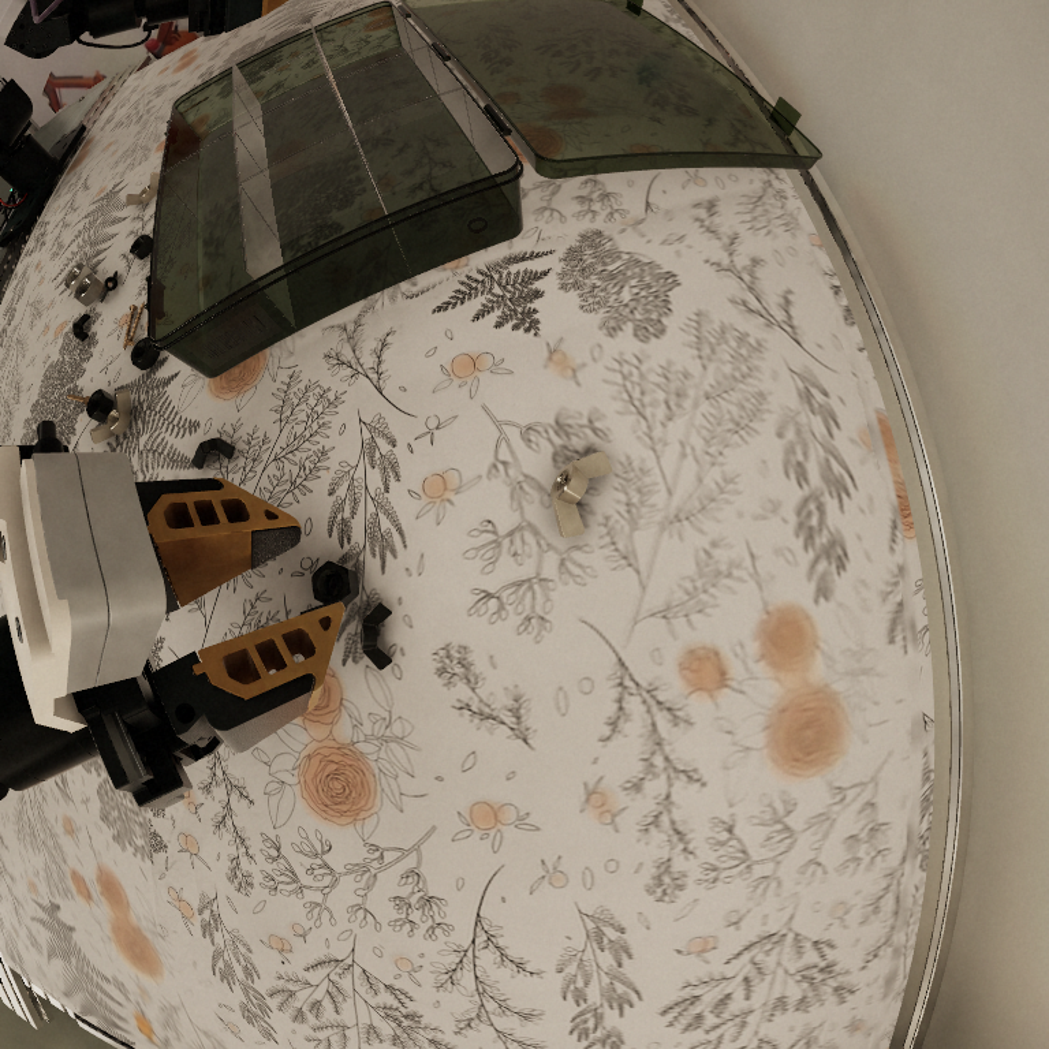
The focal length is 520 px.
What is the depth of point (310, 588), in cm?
21.5
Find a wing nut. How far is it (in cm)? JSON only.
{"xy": [564, 491], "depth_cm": 19.8}
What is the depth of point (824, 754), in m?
0.181
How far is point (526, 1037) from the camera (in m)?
0.163
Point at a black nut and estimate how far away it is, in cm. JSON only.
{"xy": [347, 592], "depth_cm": 20.2}
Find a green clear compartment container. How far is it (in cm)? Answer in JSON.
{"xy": [290, 201], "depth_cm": 23.0}
